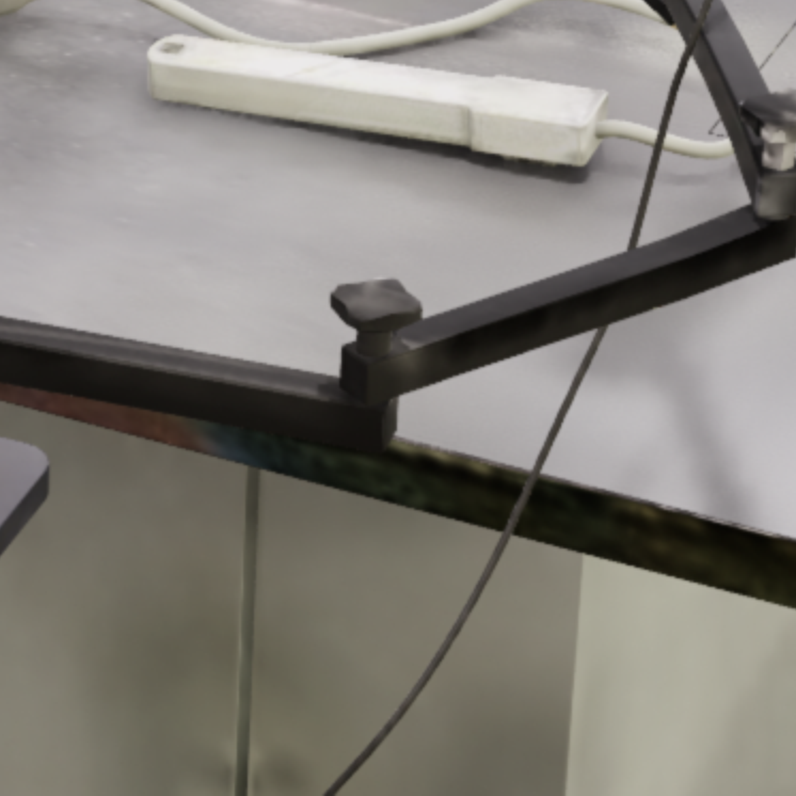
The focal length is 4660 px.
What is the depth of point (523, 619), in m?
2.686
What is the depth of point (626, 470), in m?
2.243
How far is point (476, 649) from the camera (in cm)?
270.9
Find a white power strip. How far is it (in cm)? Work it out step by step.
Position in the image: (368, 99)
Edge pixels: (147, 67), (595, 131)
Apparent size = √((595 - 147)² + (131 - 67)²) = 453 px
Physical size ≈ 25.6 cm
Distance from the camera = focal length · physical size / apparent size = 4660 · 25.6 / 453 = 263.3 cm
